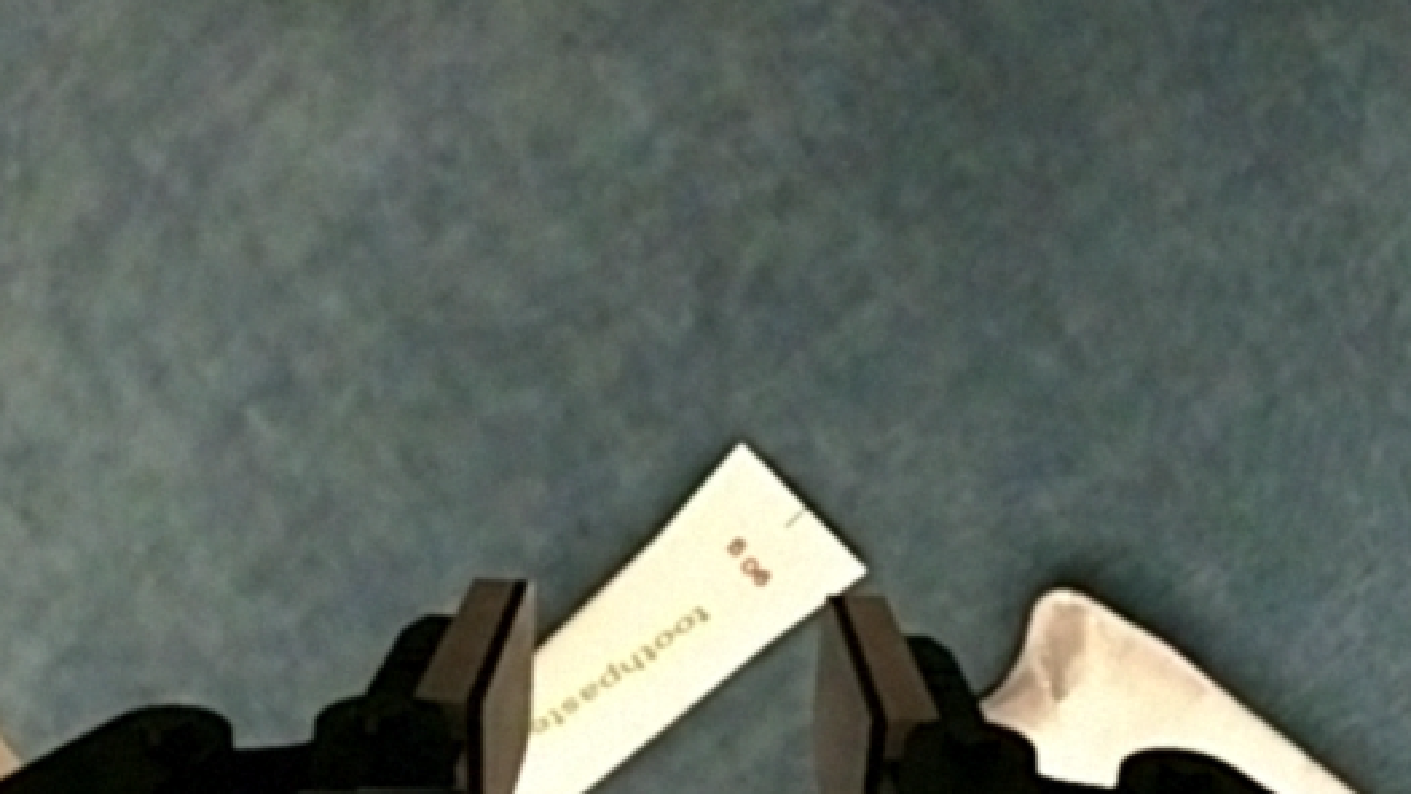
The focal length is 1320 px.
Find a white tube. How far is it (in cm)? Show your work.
Pixel: (596, 712)
Opposite edges: (582, 610), (682, 710)
Span in the image = √((682 - 582)² + (710 - 610)²) = 141 px
Physical span ≈ 4.3 cm
Depth = focal length · physical span / span in the image = 1320 · 4.3 / 141 = 40.3 cm
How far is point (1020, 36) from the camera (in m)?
0.35
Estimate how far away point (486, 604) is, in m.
0.14
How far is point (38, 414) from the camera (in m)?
0.39
